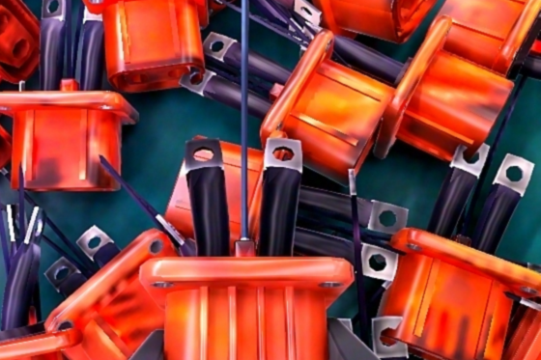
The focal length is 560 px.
Horizontally, the connector at (466, 316) is offset from the gripper to the right.
Ignoring sideways offset, the connector at (466, 316) is ahead of the fingertips along the tool axis by 0.025 meters.
